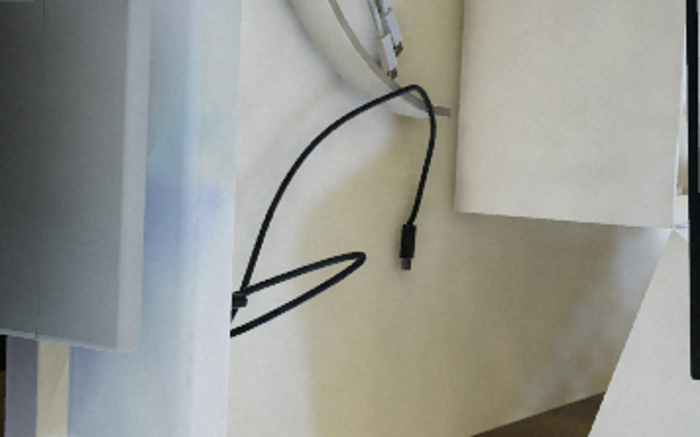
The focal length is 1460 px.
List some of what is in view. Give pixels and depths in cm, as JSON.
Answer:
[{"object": "black cable", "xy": [319, 264], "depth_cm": 63.7}, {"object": "white cable", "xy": [388, 65], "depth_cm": 80.4}]

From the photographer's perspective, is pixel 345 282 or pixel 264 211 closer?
pixel 264 211

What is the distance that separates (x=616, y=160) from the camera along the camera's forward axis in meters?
0.83

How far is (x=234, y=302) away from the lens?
609 mm

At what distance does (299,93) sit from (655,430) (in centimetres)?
28.0

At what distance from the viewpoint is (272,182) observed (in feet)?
2.40

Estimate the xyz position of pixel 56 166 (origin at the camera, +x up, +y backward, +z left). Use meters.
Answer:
(0.021, -0.585, 0.118)

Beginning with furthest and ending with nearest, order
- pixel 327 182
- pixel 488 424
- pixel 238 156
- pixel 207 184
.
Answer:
1. pixel 488 424
2. pixel 327 182
3. pixel 238 156
4. pixel 207 184

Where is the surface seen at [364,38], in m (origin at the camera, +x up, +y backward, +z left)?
(0.098, -0.792, -0.008)

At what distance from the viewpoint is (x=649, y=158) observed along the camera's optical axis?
2.684 ft

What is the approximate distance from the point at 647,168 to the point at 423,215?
0.436ft

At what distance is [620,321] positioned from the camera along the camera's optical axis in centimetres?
112.5

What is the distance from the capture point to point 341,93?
777 mm

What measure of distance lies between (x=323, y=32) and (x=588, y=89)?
18.0cm

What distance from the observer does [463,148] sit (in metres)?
0.88

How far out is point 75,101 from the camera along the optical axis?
57.8 centimetres

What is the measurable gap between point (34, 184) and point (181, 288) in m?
0.08

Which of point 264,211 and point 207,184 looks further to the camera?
point 264,211
